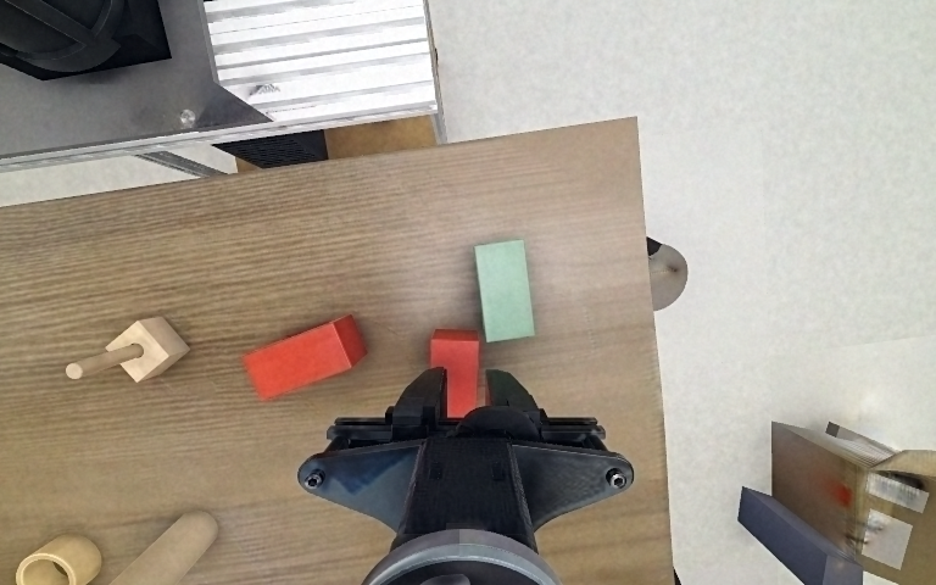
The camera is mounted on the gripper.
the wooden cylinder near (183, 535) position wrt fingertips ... left: 194 millimetres; down: 123 millimetres; forward: 45 millimetres
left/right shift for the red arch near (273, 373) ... left: 118 millimetres
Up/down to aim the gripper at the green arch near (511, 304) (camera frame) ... up
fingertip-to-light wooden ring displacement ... left: 279 millimetres; down: 147 millimetres; forward: 54 millimetres
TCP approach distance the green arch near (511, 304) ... 35 millimetres
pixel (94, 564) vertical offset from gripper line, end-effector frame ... down: 160 millimetres
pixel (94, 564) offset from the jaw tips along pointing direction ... 59 millimetres
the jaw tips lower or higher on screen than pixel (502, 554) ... higher
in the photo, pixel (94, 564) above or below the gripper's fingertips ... below
